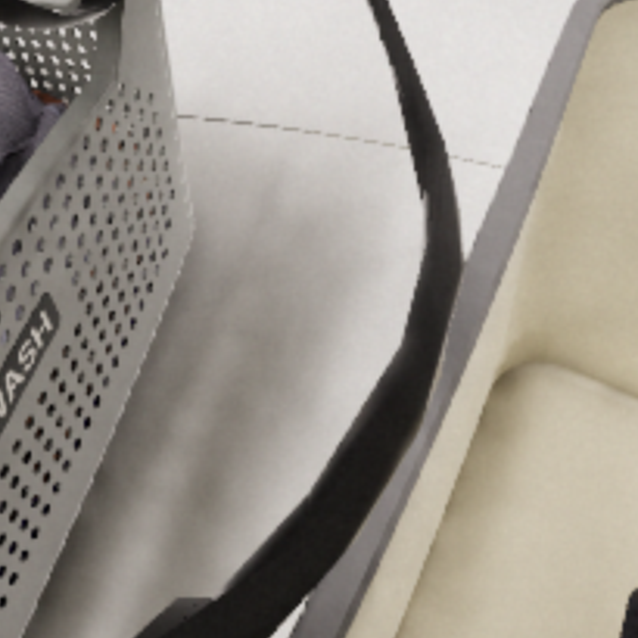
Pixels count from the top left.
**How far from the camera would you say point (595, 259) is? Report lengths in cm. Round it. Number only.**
28

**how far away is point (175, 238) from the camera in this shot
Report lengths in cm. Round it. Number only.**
36

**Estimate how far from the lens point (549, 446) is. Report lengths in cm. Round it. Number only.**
33

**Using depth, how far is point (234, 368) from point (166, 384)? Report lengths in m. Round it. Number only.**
0.03

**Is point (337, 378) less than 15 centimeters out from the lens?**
No.

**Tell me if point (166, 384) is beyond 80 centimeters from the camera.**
No.

